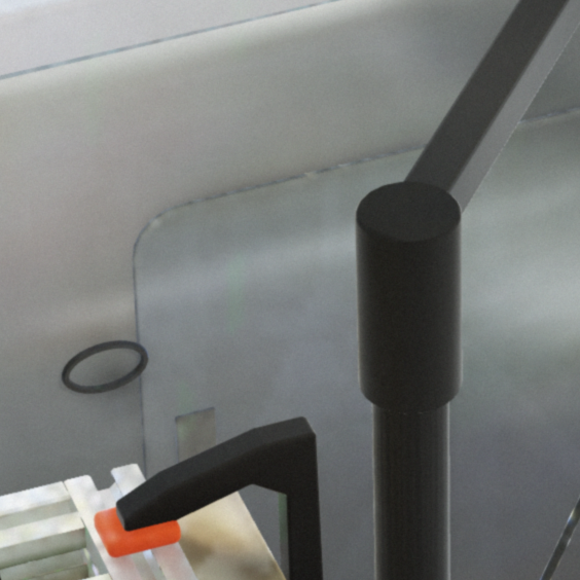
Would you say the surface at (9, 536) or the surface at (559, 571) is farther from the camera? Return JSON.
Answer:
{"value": "surface at (559, 571)"}
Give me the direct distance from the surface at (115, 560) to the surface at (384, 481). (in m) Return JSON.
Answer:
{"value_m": 0.3}
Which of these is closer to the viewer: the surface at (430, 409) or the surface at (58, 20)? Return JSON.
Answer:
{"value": "surface at (430, 409)"}
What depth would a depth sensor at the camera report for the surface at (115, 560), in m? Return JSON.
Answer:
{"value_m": 1.9}
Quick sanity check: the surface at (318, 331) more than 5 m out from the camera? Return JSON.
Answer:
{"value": false}
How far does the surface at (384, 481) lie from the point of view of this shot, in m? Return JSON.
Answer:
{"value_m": 1.6}
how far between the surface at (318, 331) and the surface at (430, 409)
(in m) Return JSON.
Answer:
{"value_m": 0.8}
